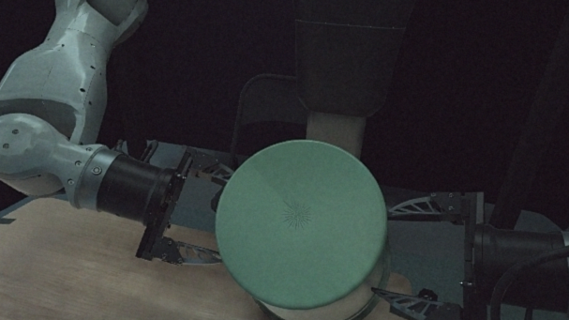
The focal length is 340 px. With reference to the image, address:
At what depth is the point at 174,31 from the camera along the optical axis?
71.04 inches

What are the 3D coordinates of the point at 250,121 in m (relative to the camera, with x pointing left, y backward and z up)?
(0.129, -1.312, 0.147)

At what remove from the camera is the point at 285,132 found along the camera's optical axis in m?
1.87

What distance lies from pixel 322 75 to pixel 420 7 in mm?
1170

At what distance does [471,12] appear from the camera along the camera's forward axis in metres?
1.42

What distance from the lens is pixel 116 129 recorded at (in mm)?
2006

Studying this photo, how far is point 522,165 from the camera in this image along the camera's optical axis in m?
1.45

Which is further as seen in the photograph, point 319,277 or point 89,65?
point 89,65

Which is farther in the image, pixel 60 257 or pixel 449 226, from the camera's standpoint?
pixel 449 226

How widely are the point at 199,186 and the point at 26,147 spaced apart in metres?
1.70

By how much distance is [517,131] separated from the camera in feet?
5.07

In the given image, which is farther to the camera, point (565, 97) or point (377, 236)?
point (565, 97)

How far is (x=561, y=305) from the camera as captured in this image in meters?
0.29

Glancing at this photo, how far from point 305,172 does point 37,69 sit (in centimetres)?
35.8

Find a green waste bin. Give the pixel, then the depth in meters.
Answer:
(305, 270), 0.305 meters

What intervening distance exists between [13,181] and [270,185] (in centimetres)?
27.7

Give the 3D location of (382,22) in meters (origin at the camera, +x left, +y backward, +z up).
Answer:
(-0.138, -0.480, 0.194)

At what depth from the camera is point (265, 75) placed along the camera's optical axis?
129.5cm
